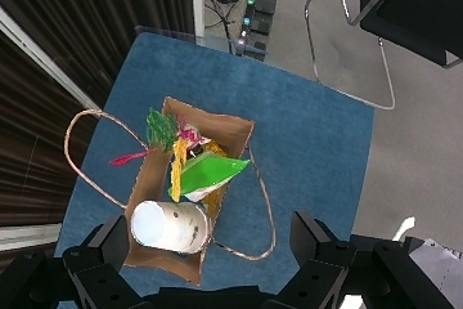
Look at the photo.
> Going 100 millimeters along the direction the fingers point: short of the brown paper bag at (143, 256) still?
Yep
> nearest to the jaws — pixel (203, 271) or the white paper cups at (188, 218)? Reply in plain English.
Of pixel (203, 271) and the white paper cups at (188, 218), the one closer to the gripper's fingertips is the white paper cups at (188, 218).
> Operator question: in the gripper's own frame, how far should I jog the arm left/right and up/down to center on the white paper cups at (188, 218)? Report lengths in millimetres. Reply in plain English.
In the gripper's frame, pointing the fingers straight at the white paper cups at (188, 218) calls for a shift of 24 millimeters left and 78 millimeters down.
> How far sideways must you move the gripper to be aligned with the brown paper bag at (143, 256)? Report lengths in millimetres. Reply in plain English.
Measured sideways from the fingers, the position of the brown paper bag at (143, 256) is 86 millimeters left.
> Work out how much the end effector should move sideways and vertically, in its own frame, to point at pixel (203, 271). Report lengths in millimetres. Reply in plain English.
The in-plane displacement from the gripper axis to pixel (203, 271) amounts to 6 millimeters left and 271 millimeters down.
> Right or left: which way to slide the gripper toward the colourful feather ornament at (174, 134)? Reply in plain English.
The colourful feather ornament at (174, 134) lies to the gripper's left.
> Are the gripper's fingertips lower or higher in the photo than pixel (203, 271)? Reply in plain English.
In the photo, the gripper's fingertips appear higher than pixel (203, 271).
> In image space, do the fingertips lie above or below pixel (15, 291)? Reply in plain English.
In the frame, the fingertips are above pixel (15, 291).
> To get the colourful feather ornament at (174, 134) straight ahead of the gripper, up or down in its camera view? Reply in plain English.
Going by the hand-eye camera, the hand must shift toward the colourful feather ornament at (174, 134) up.
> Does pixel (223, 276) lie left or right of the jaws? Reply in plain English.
Pixel (223, 276) is positioned to the gripper's right.
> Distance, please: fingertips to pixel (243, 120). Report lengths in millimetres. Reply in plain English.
The gap from the gripper tips to pixel (243, 120) is around 207 millimeters.
